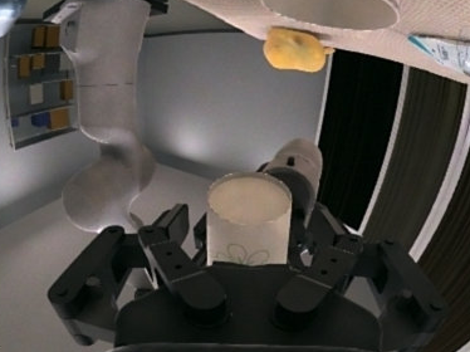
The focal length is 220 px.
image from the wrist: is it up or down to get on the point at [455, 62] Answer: Up
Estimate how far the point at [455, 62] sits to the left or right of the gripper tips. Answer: Right: 33 centimeters
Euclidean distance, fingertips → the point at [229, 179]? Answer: Around 3 centimeters
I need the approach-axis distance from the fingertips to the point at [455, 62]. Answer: Around 11 centimeters
